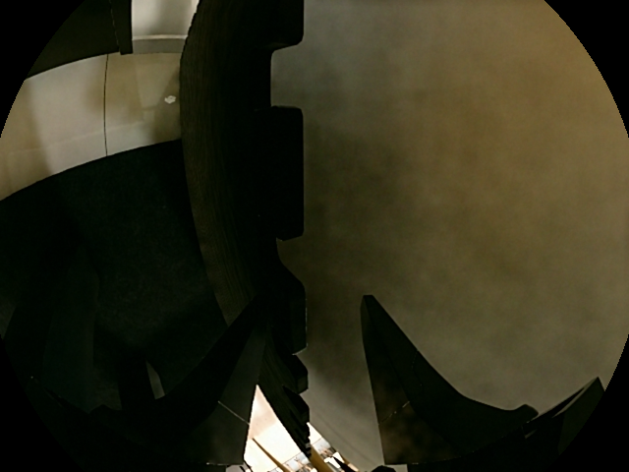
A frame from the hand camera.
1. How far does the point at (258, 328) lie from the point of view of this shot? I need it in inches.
3.1 in
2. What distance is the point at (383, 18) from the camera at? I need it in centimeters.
12.6 cm
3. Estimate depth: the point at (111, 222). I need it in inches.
17.2 in
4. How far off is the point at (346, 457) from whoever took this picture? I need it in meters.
0.440 m
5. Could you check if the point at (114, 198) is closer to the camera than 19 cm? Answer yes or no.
No
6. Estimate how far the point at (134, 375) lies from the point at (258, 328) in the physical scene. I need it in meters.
0.889 m
